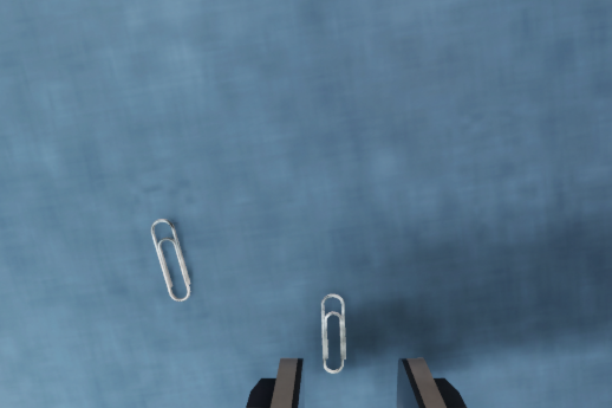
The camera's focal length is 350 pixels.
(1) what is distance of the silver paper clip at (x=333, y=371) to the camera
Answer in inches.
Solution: The camera is 4.7 inches from the silver paper clip at (x=333, y=371).
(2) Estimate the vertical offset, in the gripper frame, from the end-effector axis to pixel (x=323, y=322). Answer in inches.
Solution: The gripper's vertical error to pixel (x=323, y=322), expressed in its own frame, is 0.5 inches up.
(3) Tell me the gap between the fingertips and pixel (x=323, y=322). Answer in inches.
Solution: Approximately 0.9 inches.
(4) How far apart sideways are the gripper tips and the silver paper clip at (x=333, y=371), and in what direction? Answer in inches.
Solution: Estimate: 0.2 inches left.
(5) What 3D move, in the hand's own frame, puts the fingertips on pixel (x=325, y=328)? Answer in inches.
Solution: Go 0.3 inches left, 0.4 inches up and 0.7 inches forward.
